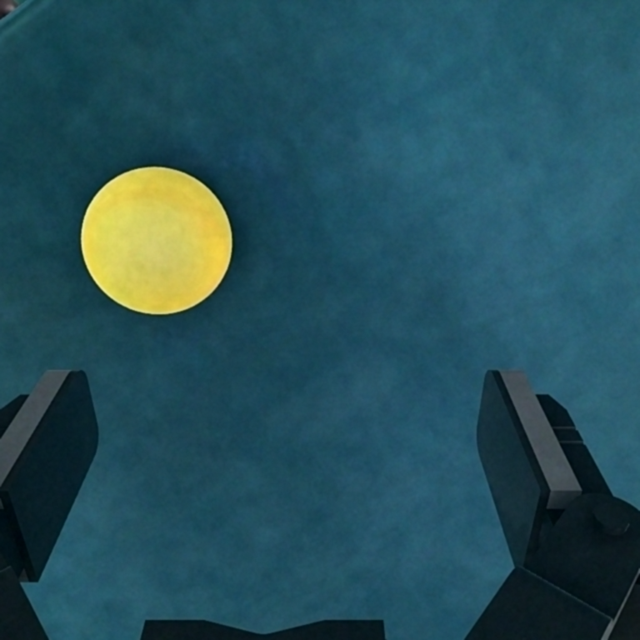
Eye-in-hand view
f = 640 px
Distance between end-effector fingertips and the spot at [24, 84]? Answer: about 167 millimeters
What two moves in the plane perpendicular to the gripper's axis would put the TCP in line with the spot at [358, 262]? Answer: right: 23 millimeters, down: 20 millimeters
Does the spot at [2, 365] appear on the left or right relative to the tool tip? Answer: left
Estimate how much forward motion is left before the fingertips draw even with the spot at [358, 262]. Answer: about 112 millimeters
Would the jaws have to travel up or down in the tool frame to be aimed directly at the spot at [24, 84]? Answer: up
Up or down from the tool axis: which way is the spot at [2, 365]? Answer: down
